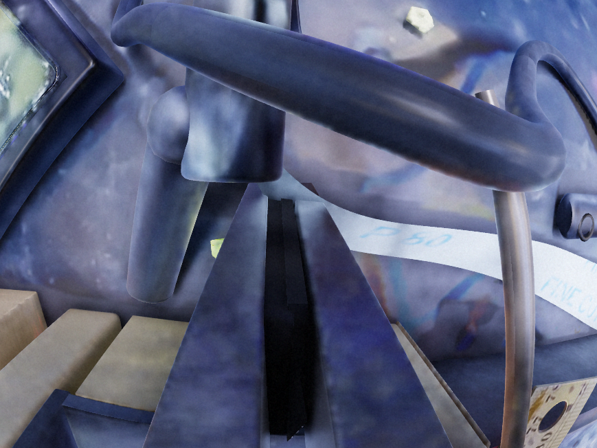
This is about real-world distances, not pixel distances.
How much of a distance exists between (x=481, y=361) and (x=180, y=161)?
0.108 m

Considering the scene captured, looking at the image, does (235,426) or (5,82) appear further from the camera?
(5,82)

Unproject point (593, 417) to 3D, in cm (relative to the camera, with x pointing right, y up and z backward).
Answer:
(9.3, -6.0, -6.5)

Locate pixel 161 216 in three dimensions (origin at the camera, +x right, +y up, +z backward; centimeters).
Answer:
(-2.2, 0.1, -5.2)

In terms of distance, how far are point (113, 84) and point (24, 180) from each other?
1.30 inches

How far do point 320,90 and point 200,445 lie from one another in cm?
2.3

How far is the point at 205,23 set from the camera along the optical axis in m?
0.021

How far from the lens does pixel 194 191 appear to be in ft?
0.164

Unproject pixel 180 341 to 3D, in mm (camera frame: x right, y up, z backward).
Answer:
(-28, -28, -75)

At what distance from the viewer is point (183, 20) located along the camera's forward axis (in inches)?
0.89

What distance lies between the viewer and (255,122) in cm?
4.0

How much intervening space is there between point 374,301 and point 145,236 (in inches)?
1.64

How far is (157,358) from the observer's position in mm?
66

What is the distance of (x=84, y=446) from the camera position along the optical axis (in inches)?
1.78

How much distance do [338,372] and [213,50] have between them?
26 millimetres

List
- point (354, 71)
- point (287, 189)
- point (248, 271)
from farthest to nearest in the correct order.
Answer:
1. point (287, 189)
2. point (248, 271)
3. point (354, 71)

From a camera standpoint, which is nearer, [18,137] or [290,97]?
[290,97]

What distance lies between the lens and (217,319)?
30mm

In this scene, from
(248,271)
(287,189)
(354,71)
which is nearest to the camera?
(354,71)

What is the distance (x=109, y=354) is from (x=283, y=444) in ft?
0.141

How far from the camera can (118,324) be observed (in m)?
0.081

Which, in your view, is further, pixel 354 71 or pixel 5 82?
pixel 5 82

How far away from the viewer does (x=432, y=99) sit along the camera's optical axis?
0.017 meters
